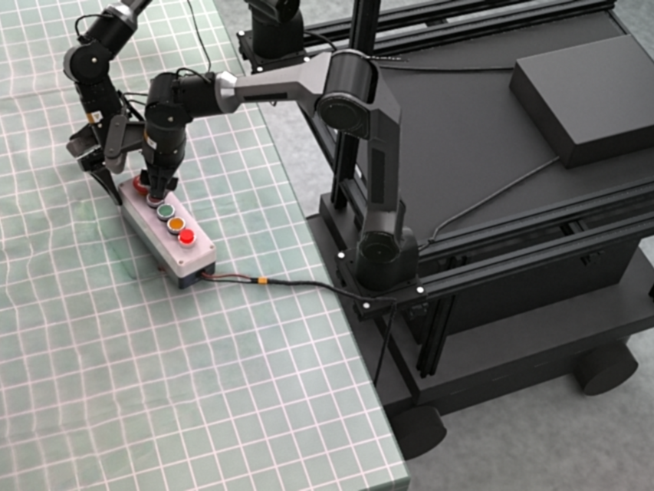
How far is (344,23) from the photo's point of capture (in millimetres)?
2087

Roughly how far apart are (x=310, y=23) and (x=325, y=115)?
1864 millimetres

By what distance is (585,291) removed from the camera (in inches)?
90.19

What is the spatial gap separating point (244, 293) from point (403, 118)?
53.7cm

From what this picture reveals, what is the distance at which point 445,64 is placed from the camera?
206.6 cm

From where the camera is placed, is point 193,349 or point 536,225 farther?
point 536,225

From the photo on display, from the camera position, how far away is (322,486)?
4.709ft

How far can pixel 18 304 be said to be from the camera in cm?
157.4

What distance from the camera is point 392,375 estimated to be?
219.8cm

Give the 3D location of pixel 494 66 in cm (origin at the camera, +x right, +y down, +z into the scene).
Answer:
(33.2, -35.4, 207.5)

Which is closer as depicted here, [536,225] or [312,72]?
[312,72]

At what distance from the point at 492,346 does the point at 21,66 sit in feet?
3.55

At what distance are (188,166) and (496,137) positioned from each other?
58.3cm

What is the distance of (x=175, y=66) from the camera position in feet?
6.28

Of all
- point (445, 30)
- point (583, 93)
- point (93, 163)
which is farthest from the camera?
point (445, 30)

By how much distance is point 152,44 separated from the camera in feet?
6.37

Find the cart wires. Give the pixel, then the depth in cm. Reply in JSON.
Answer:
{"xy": [488, 199], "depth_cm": 185.1}

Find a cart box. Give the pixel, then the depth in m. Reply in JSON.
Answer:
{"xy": [575, 96], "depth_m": 1.939}

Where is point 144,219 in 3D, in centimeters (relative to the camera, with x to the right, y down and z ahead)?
(-27.9, -4.0, 161.3)
